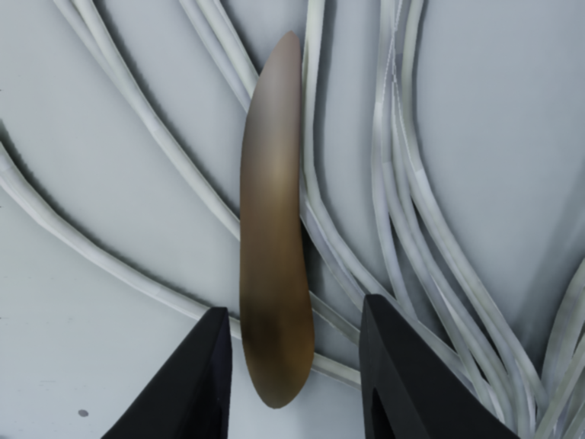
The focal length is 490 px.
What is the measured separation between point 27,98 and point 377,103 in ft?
0.186

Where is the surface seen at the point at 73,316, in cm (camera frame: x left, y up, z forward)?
(4.6, -2.0, 10.3)

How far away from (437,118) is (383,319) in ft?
0.109

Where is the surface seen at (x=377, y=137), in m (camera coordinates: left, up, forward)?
(-0.013, 0.013, 0.078)

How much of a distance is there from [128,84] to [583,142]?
0.241ft

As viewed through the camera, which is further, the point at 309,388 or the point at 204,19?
the point at 309,388

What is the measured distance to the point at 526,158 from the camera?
3.22 inches

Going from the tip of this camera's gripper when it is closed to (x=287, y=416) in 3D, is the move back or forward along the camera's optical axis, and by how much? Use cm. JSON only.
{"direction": "forward", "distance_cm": 2.8}

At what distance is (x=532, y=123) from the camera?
7.9 cm

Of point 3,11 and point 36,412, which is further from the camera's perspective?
point 36,412

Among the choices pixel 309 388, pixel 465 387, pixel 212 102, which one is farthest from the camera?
pixel 309 388

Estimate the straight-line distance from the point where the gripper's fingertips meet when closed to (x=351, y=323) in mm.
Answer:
18

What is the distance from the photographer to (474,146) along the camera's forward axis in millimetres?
81

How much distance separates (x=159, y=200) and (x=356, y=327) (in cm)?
4.7

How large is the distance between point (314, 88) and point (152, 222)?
3.9cm

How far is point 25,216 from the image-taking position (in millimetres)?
91

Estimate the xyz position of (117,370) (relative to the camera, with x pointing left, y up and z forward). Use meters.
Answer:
(0.039, -0.034, 0.110)

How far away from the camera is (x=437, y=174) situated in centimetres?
8.4

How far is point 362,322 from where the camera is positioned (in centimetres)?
8.5

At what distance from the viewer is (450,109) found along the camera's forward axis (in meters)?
0.078

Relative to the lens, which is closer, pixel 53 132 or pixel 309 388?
pixel 53 132

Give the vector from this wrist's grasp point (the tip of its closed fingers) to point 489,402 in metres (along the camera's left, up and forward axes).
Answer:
(-0.041, -0.020, 0.015)

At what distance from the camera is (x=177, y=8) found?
7.2 centimetres

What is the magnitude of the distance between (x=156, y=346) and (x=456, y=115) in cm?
7.6

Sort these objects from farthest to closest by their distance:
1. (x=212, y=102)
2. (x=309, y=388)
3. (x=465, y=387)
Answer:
(x=309, y=388) > (x=212, y=102) > (x=465, y=387)

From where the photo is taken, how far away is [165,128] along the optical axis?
0.080m

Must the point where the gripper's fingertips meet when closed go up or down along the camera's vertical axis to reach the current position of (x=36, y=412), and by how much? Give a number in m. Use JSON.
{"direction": "down", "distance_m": 0.028}
